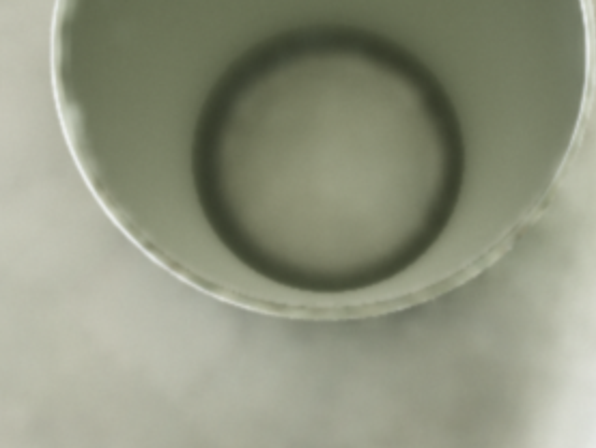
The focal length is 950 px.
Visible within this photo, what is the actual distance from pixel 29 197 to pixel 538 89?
0.350 ft

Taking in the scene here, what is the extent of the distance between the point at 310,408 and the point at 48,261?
2.36 inches

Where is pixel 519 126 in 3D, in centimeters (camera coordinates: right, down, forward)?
(3.4, -1.5, 14.6)

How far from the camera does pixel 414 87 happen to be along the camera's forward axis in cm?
19.1

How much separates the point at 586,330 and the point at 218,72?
88mm

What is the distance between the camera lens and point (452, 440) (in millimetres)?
185

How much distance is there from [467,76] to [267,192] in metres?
0.046

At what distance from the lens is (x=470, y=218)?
159mm

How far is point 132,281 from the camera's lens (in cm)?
19.2

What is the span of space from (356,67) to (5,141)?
7.2 centimetres

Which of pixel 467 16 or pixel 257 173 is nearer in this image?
pixel 467 16

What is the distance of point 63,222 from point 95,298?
0.054ft

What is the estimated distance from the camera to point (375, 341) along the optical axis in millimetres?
188

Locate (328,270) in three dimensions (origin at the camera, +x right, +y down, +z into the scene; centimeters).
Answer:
(0.6, 0.9, 18.7)

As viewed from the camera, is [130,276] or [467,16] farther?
[130,276]

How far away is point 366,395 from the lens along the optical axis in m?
0.187

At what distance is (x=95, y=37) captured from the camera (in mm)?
132

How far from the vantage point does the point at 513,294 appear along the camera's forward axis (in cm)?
18.8

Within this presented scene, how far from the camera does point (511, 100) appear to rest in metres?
0.151

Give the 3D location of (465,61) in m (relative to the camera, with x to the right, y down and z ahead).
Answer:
(0.030, -0.029, 0.169)
